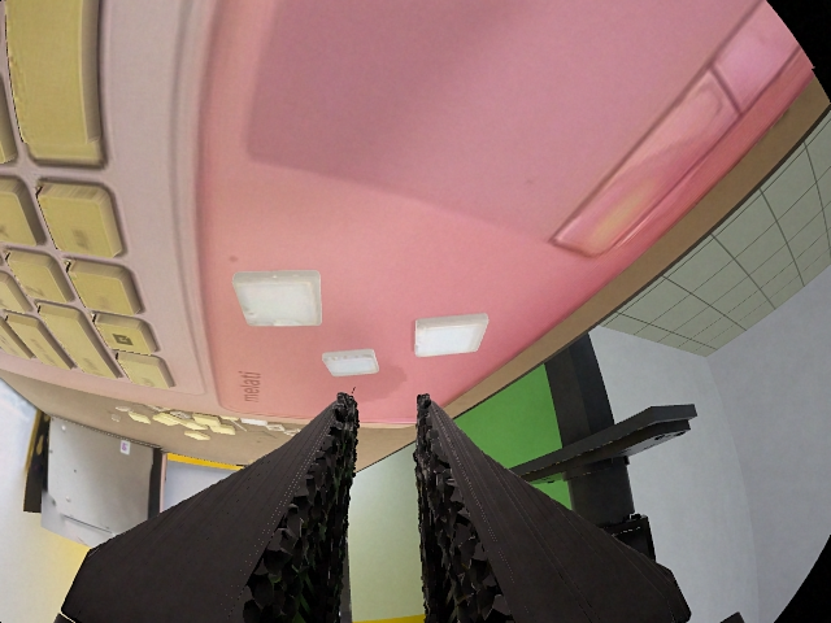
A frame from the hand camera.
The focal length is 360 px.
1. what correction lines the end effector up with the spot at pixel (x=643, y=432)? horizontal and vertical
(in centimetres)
right: 18.8 cm / down: 11.4 cm
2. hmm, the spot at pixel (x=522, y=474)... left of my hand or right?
right
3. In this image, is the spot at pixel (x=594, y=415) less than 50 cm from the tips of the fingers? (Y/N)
Y
